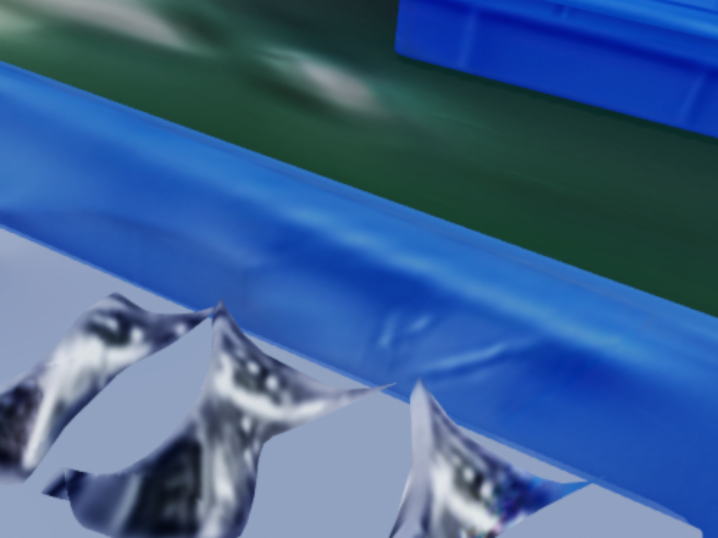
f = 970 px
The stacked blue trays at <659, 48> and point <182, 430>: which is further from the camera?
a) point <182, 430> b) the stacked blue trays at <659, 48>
b
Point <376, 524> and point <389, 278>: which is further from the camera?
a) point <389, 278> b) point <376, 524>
a
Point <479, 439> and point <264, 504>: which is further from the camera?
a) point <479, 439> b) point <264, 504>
a
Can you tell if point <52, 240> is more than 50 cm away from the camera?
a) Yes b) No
b
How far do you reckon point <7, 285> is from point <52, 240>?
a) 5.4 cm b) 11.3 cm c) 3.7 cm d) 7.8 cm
c
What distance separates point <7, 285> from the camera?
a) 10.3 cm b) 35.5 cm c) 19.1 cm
b
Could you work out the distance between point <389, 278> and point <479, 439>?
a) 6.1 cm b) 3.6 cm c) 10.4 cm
a
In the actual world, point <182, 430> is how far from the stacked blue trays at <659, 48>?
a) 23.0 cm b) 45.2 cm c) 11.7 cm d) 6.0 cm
b
